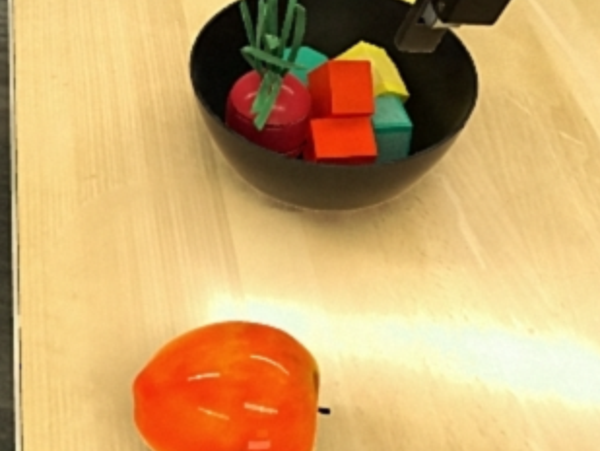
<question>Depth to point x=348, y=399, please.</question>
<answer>About 49.1 cm.</answer>
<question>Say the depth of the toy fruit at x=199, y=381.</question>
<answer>About 40.7 cm.</answer>
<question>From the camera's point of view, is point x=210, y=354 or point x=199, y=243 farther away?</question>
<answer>Point x=199, y=243.</answer>
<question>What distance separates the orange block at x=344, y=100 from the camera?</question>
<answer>About 56.0 cm.</answer>
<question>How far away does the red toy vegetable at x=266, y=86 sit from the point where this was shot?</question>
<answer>About 52.0 cm.</answer>
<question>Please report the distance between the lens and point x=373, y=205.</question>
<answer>About 56.2 cm.</answer>
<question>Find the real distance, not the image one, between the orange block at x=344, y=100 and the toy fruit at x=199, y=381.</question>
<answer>About 21.9 cm.</answer>
